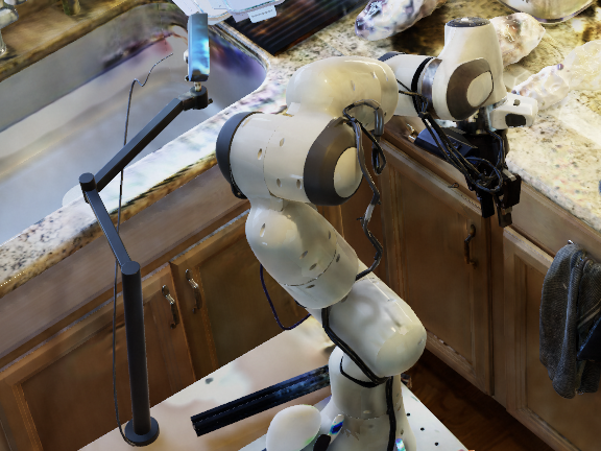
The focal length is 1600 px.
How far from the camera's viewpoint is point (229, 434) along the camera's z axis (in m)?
2.75

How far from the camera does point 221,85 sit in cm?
338.1

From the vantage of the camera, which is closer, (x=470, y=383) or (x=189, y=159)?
(x=189, y=159)

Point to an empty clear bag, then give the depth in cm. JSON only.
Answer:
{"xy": [598, 72], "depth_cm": 300.6}

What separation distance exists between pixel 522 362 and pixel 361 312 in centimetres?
106.7

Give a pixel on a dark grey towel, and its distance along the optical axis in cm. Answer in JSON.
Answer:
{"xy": [561, 312], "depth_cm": 295.6}

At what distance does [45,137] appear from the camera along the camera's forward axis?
11.114ft

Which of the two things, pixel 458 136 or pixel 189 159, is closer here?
pixel 458 136

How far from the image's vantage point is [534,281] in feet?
10.20

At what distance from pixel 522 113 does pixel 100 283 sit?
3.023ft

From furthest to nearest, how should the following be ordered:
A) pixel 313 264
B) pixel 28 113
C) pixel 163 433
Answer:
pixel 28 113 → pixel 163 433 → pixel 313 264

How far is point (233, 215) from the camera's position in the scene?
3182 millimetres

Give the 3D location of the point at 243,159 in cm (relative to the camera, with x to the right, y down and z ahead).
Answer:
(-7.7, -8.9, 215.6)

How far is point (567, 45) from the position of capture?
3.11m

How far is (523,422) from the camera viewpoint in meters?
3.44

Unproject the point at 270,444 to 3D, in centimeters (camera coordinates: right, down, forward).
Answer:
(-4.7, 34.8, 254.7)

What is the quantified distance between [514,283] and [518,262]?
6.3 centimetres

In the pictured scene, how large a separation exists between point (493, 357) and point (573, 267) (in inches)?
24.27

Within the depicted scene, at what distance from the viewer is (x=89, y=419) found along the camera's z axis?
3.21 meters
